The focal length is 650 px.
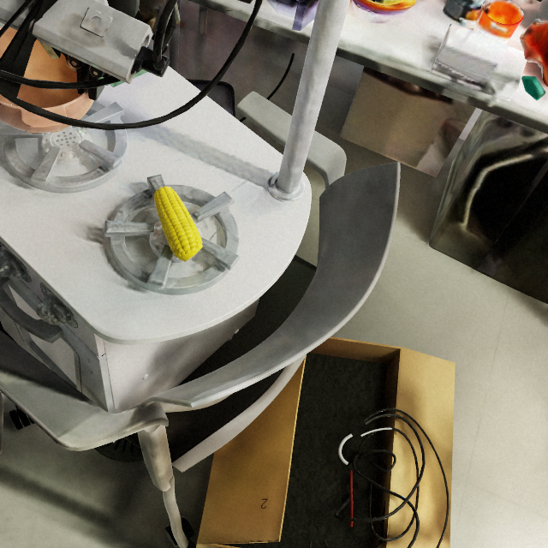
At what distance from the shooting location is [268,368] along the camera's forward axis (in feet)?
2.43

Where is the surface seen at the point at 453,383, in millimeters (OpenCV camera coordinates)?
(362, 220, 1318)

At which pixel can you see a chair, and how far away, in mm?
[216,395], 709 mm

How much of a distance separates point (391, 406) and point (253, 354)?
53.7cm

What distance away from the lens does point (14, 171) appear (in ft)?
2.26

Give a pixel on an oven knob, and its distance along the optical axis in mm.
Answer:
[48, 306], 660 mm

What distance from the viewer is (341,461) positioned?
121.8 cm

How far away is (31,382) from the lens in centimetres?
82.4

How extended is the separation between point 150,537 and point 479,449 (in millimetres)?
786

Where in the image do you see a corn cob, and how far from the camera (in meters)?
(169, 205), 0.642 meters

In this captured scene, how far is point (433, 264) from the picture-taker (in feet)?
5.97

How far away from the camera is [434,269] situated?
1811 millimetres

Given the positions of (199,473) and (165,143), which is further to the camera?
(199,473)

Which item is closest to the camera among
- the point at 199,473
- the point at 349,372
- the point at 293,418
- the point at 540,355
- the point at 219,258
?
the point at 219,258

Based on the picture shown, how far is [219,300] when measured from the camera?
25.65 inches

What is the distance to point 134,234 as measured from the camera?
0.65 meters

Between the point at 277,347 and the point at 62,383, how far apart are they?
279 mm

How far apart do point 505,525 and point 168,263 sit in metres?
1.20

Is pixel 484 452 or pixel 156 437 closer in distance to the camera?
pixel 156 437

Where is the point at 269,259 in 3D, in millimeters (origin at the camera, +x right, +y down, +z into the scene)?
(-5, -15, 686)
